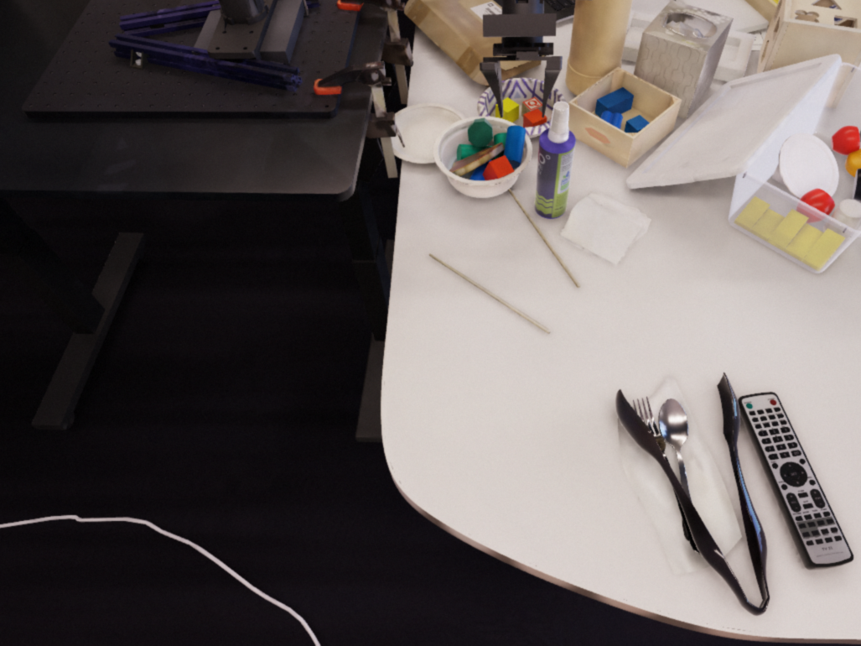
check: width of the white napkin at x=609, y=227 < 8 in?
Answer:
Yes.
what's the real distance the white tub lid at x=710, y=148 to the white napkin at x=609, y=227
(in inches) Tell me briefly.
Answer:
Close to 7.5 in.
